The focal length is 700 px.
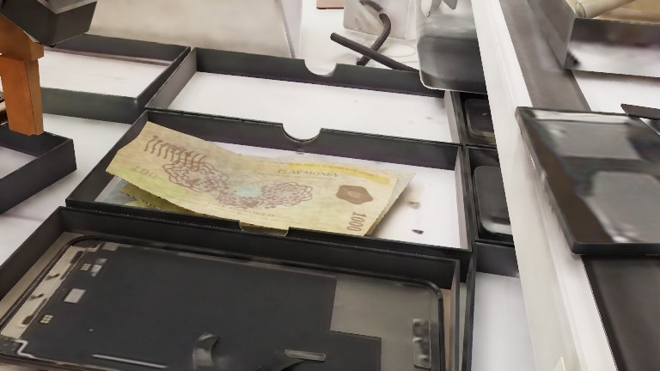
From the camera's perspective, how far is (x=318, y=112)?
0.43m

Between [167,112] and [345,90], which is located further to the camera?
[345,90]

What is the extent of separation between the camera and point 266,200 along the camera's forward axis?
0.32 m

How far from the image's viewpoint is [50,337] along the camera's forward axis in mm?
242

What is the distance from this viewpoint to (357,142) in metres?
0.38

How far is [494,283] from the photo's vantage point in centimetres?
29.0

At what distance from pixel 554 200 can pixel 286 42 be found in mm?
359

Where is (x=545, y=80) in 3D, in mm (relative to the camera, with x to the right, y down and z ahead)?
(67, -33, 217)

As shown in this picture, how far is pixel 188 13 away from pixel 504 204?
258 mm

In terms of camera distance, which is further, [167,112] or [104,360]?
[167,112]

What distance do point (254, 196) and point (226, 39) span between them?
19.1cm

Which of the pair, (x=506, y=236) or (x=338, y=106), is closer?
(x=506, y=236)

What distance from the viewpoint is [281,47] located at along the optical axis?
482 mm

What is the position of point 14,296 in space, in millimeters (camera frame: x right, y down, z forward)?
(-119, 42, 262)

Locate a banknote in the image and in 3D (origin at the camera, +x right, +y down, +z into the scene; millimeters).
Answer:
(282,193), at (-23, 4, 329)

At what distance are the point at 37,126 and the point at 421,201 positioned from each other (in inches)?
7.19

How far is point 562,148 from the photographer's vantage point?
0.17 metres

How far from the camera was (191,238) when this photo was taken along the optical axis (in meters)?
0.29
